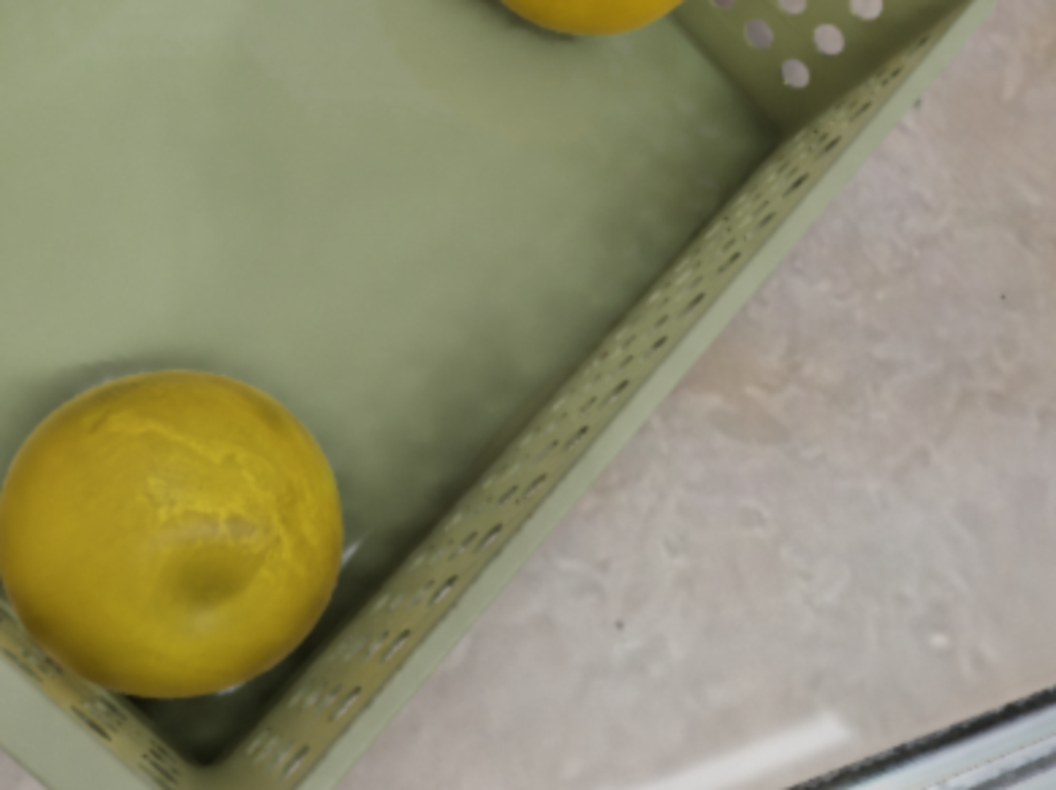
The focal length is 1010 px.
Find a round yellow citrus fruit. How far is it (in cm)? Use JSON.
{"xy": [172, 571], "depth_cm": 20.0}
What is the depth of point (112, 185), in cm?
25.6
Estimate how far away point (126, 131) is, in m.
0.26
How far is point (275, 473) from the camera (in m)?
0.21
